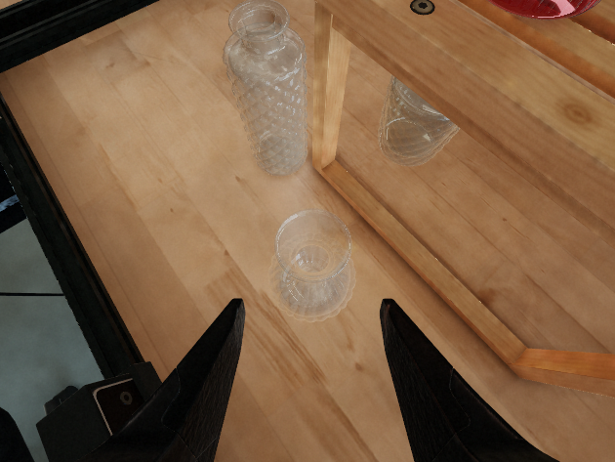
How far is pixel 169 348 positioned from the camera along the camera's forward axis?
0.730 feet

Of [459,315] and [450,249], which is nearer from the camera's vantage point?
[459,315]

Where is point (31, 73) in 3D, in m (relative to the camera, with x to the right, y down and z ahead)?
(-0.329, -0.188, 0.330)

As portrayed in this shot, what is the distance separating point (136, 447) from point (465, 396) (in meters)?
0.083

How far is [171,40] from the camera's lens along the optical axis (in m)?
0.348

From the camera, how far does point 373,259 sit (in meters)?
0.247

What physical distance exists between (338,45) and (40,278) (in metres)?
1.329

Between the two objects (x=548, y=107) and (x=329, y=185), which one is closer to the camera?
(x=548, y=107)

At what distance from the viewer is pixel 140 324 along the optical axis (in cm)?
22.9

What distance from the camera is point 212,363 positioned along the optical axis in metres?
0.084

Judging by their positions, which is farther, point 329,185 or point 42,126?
point 42,126

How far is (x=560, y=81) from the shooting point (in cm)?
9.6

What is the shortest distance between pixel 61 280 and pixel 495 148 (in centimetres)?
30.5

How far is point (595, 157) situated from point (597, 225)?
3.0 cm

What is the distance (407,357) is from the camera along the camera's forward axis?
89 millimetres

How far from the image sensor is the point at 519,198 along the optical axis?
26.6 cm

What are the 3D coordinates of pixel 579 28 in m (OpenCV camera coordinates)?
(0.104, -0.077, 0.105)

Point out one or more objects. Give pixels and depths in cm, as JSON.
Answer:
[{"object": "clear vase", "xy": [323, 241], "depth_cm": 15.3}, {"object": "wooden slatted shelf", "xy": [502, 105], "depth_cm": 9.8}]
